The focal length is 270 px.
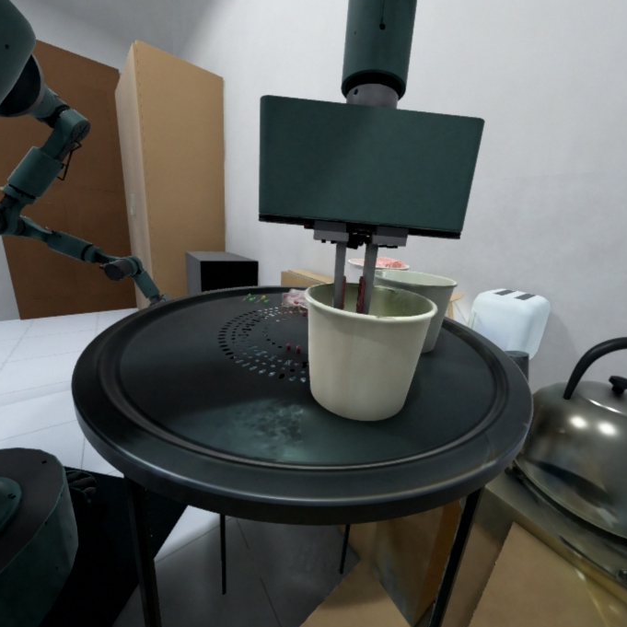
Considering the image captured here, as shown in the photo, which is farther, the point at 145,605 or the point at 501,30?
the point at 501,30

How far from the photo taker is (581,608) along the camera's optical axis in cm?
32.9

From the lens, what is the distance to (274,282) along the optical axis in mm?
1550

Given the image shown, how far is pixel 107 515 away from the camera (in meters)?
0.907

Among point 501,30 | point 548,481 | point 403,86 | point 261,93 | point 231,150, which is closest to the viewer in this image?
point 403,86

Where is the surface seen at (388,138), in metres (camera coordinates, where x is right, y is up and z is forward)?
(0.051, 0.118, 0.171)

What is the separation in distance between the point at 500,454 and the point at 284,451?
0.448 ft

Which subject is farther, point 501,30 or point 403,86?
point 501,30

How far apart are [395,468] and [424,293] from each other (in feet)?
0.639

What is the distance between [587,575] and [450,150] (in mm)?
574

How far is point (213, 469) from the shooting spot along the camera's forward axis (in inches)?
5.85

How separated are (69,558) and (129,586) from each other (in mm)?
162

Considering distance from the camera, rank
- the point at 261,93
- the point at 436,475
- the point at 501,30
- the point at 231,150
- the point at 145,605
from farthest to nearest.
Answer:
the point at 231,150 > the point at 261,93 > the point at 501,30 > the point at 145,605 > the point at 436,475

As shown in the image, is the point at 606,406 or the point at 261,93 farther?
the point at 261,93

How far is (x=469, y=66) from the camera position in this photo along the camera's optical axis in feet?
2.117

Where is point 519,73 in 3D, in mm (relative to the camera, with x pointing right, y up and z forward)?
(483, 562, 570)

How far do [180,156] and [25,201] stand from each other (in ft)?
3.797

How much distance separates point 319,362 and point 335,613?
0.624ft

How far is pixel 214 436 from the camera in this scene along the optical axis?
18.4 cm

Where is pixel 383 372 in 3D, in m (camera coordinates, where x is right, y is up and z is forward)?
(0.050, -0.040, 0.186)

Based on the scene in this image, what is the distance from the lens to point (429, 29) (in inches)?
27.72

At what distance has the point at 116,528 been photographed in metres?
0.871

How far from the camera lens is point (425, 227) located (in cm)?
18.6
